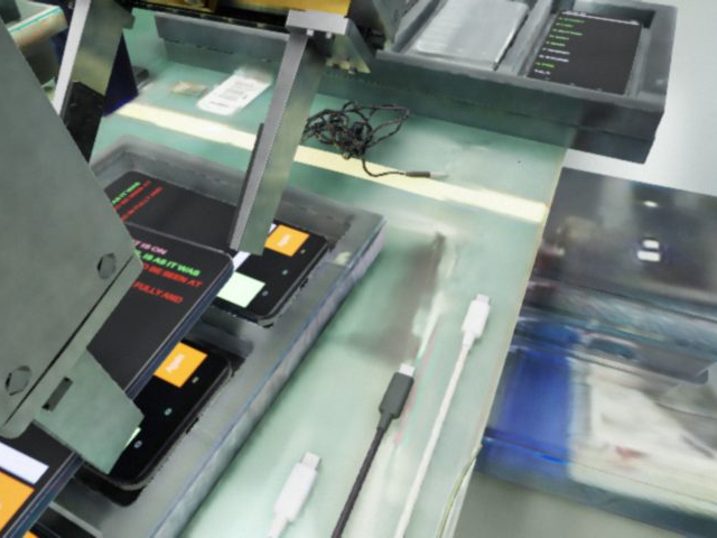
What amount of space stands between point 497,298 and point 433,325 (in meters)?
0.043

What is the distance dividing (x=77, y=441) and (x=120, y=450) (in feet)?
0.096

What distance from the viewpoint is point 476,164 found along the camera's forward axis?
0.424 metres

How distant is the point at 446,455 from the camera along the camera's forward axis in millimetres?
261

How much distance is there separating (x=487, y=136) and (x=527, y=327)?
0.454 m

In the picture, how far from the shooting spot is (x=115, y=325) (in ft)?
0.777

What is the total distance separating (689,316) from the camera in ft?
2.187

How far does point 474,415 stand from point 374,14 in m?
0.182

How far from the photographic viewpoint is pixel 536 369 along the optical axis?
36.71 inches

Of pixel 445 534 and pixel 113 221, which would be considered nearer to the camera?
pixel 113 221

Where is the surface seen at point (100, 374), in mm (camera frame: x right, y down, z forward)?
(-82, 34, 181)

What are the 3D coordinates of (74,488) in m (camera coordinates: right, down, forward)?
(-0.112, 0.086, 0.224)

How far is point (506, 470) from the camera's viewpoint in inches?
37.30

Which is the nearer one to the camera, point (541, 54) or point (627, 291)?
point (541, 54)

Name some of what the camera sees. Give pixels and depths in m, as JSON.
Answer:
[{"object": "tangled black cord", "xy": [329, 130], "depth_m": 0.400}, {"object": "dark grey tray", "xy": [590, 145], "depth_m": 0.432}, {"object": "black cable plug", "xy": [403, 386], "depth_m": 0.279}, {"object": "white cable plug", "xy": [473, 331], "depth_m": 0.305}]

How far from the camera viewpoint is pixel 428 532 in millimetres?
237

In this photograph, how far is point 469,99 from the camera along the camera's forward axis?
1.457 ft
